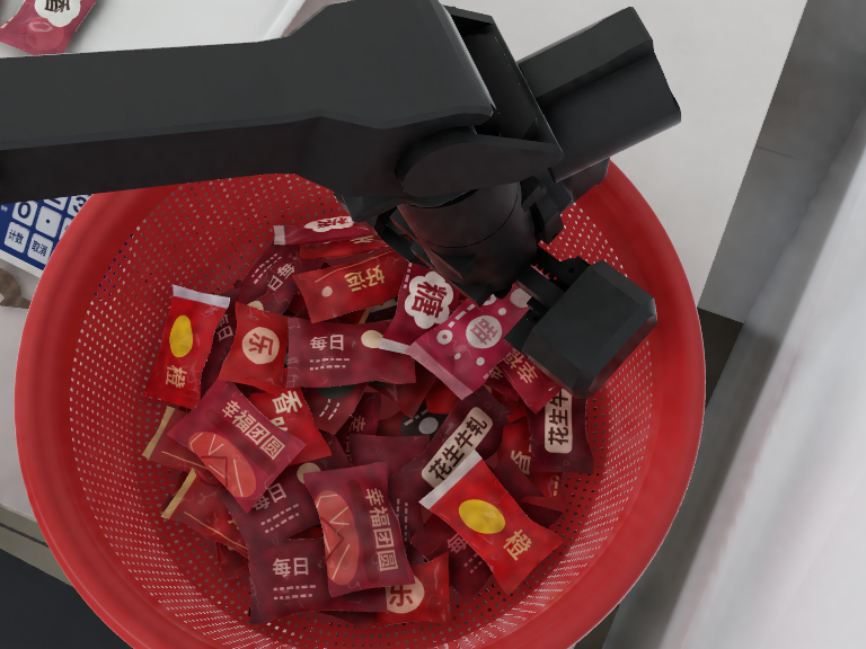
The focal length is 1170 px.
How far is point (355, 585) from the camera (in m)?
0.65
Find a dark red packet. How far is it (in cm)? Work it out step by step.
Position in the image: (363, 514)
Edge pixels: (345, 468), (372, 588)
Span in pixels = √((372 - 345)² + (588 - 468)²) = 123 px
Physical span ≈ 7.0 cm
Distance = focal length · physical span / span in pixels = 1170 · 7.0 / 123 = 66.6 cm
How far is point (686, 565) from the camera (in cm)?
74.0
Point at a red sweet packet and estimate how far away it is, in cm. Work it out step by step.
Position in the image: (183, 372)
Edge pixels: (171, 402), (201, 292)
Span in pixels = √((201 - 171)² + (402 - 292)²) = 114 px
Physical span ≈ 6.9 cm
Distance = focal length · physical span / span in pixels = 1170 · 6.9 / 114 = 70.8 cm
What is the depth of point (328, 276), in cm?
71.6
